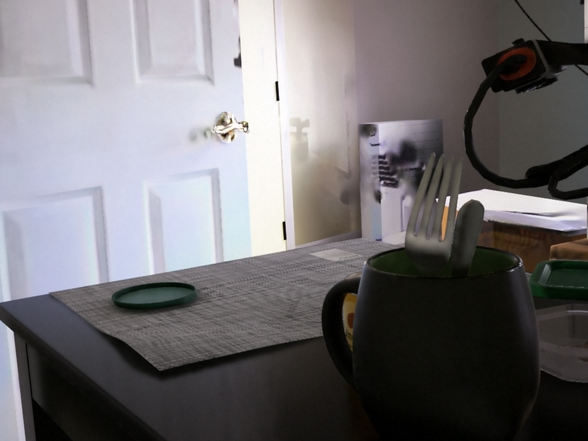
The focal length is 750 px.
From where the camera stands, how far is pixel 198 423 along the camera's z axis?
1.590ft

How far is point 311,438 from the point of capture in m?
0.454

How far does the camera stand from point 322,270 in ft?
2.934

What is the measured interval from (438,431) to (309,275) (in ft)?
1.603

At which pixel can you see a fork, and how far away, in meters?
(434, 252), 0.370 meters

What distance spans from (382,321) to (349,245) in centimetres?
63.4

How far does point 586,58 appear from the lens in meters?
0.493

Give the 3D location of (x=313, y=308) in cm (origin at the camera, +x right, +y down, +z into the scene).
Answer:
(1.9, 8.6, 73.2)

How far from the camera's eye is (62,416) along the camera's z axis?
705 mm

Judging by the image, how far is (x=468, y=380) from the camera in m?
0.380

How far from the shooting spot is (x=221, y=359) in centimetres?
60.3

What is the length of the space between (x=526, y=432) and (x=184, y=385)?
0.241m

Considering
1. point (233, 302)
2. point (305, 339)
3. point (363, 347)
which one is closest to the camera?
point (363, 347)

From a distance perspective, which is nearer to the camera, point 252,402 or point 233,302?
point 252,402

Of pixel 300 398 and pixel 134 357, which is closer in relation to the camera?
pixel 300 398

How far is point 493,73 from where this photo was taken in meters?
0.438

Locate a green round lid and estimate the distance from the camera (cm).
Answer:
(130,294), 81.0 cm

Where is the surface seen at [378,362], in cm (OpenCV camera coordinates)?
(4.5, 7.5, 39.9)

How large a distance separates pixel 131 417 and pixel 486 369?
249mm
